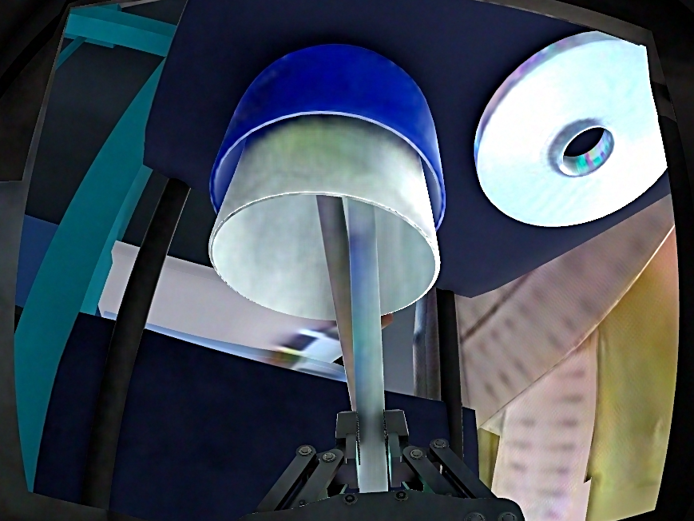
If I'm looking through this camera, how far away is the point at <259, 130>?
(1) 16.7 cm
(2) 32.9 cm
1
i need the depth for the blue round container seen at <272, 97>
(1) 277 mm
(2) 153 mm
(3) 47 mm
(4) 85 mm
2
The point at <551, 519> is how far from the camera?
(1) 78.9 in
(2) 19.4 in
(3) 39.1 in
2
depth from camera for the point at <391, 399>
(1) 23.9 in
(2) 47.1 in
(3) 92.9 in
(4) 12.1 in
4
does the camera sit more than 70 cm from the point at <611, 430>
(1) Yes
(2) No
2
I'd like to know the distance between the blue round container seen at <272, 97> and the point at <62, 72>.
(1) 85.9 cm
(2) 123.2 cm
1
